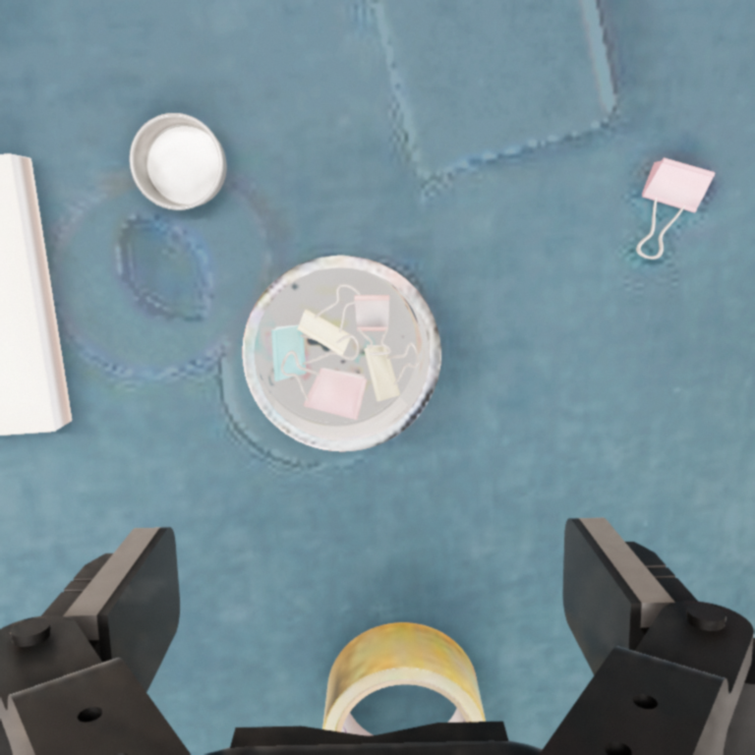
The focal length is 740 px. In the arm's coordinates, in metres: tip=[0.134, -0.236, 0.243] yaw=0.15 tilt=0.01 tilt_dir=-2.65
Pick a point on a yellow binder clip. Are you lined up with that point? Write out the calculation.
Yellow binder clip: at (323, 331)
Where the gripper would land: (377, 342)
Error right in the image: about -0.031 m
Error up in the image: about 0.009 m
Image right, in the arm's axes = (cos(yaw), sin(yaw)) = (cos(0.15), sin(0.15)) = (0.989, 0.149)
Image up, in the arm's axes = (-sin(yaw), cos(yaw)) = (-0.149, 0.989)
Move = error right * image right + error up * image up = -0.031 * (0.989, 0.149) + 0.009 * (-0.149, 0.989) = (-0.032, 0.004) m
Goal = tip + move = (0.134, -0.236) + (-0.032, 0.004) = (0.102, -0.232) m
Length of the move = sqrt((-0.032)^2 + 0.004^2) = 0.032 m
Lined up (within 0.02 m)? 0.032 >= 0.02, so no
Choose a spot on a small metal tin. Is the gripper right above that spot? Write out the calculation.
Small metal tin: at (167, 145)
Where the gripper would land: (377, 342)
Error right in the image: about -0.116 m
Error up in the image: about 0.115 m
Image right, in the arm's axes = (cos(yaw), sin(yaw)) = (cos(0.15), sin(0.15)) = (0.989, 0.149)
Image up, in the arm's axes = (-sin(yaw), cos(yaw)) = (-0.149, 0.989)
Move = error right * image right + error up * image up = -0.116 * (0.989, 0.149) + 0.115 * (-0.149, 0.989) = (-0.132, 0.096) m
Goal = tip + move = (0.134, -0.236) + (-0.132, 0.096) = (0.002, -0.140) m
Length of the move = sqrt((-0.132)^2 + 0.096^2) = 0.163 m
Lined up (within 0.02 m)? 0.163 >= 0.02, so no
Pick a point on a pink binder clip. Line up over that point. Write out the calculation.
Pink binder clip: at (366, 307)
Where the gripper would land: (377, 342)
Error right in the image: about -0.006 m
Error up in the image: about 0.022 m
Image right, in the arm's axes = (cos(yaw), sin(yaw)) = (cos(0.15), sin(0.15)) = (0.989, 0.149)
Image up, in the arm's axes = (-sin(yaw), cos(yaw)) = (-0.149, 0.989)
Move = error right * image right + error up * image up = -0.006 * (0.989, 0.149) + 0.022 * (-0.149, 0.989) = (-0.009, 0.021) m
Goal = tip + move = (0.134, -0.236) + (-0.009, 0.021) = (0.125, -0.215) m
Length of the move = sqrt((-0.009)^2 + 0.021^2) = 0.023 m
Lined up to begin with (within 0.02 m)? 0.023 >= 0.02, so no
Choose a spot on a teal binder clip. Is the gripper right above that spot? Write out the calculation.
Teal binder clip: at (295, 342)
Where the gripper would land: (377, 342)
Error right in the image: about -0.048 m
Error up in the image: about 0.002 m
Image right, in the arm's axes = (cos(yaw), sin(yaw)) = (cos(0.15), sin(0.15)) = (0.989, 0.149)
Image up, in the arm's axes = (-sin(yaw), cos(yaw)) = (-0.149, 0.989)
Move = error right * image right + error up * image up = -0.048 * (0.989, 0.149) + 0.002 * (-0.149, 0.989) = (-0.048, -0.005) m
Goal = tip + move = (0.134, -0.236) + (-0.048, -0.005) = (0.086, -0.241) m
Length of the move = sqrt((-0.048)^2 + (-0.005)^2) = 0.048 m
Lined up (within 0.02 m)? 0.048 >= 0.02, so no
